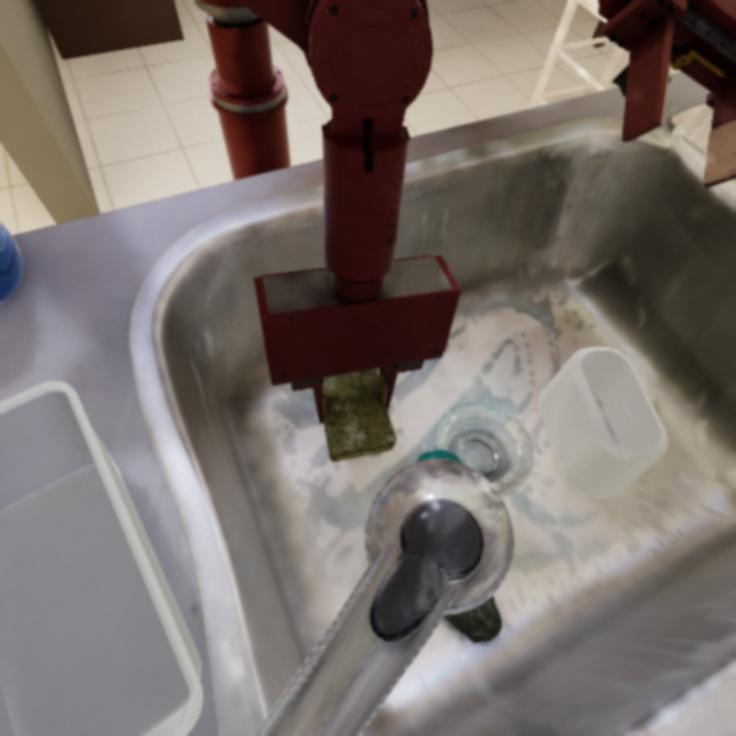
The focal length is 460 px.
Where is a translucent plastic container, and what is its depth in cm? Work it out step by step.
Location: (591, 437)
Opposite edges: (568, 359), (630, 484)
Size in pixels = √((630 - 568)² + (484 - 359)²) = 140 px
Physical size ≈ 14.8 cm
Depth = focal length · physical size / size in pixels = 460 · 14.8 / 140 = 48.6 cm
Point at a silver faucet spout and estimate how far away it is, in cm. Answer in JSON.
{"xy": [447, 562], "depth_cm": 15.1}
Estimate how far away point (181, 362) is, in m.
0.401
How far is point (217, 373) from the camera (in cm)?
52.2
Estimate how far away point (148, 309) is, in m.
0.357
